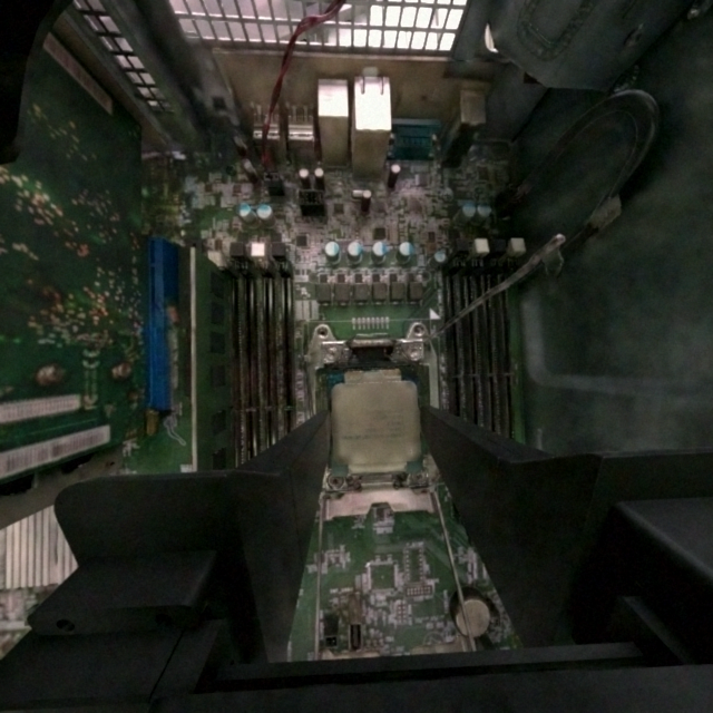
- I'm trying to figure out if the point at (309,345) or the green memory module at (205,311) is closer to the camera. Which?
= green memory module at (205,311)
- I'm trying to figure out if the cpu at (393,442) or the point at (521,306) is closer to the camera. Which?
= cpu at (393,442)
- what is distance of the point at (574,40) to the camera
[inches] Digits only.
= 3.0
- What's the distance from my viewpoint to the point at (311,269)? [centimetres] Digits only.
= 12.8
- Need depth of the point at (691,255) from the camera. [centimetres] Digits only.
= 7.1
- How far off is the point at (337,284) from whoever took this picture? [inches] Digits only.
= 4.8
